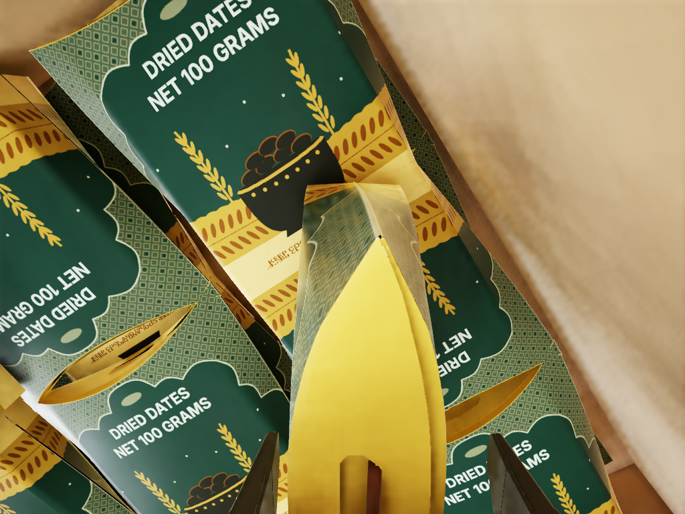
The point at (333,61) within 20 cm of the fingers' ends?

yes

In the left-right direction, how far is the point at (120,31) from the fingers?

10.8 cm to the left

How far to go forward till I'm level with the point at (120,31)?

10.6 cm

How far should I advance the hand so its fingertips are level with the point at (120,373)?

11.5 cm

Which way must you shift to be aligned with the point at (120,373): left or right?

left

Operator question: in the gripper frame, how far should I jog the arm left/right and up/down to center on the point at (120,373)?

13.9 cm to the left, then 4.0 cm down

